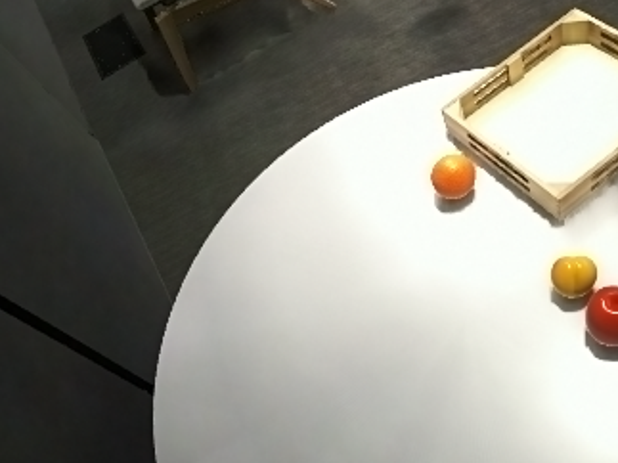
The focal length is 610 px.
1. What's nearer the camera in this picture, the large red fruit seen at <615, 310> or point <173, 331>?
the large red fruit seen at <615, 310>
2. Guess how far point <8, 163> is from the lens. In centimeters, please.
164.9 centimeters
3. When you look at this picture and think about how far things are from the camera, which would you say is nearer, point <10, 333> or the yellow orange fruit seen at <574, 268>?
the yellow orange fruit seen at <574, 268>
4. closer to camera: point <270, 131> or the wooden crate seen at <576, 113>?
the wooden crate seen at <576, 113>
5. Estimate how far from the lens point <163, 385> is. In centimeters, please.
98.0 centimeters
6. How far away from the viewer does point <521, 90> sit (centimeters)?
103.6 centimeters
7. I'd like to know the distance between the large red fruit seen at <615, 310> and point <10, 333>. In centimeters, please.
95.4 centimeters
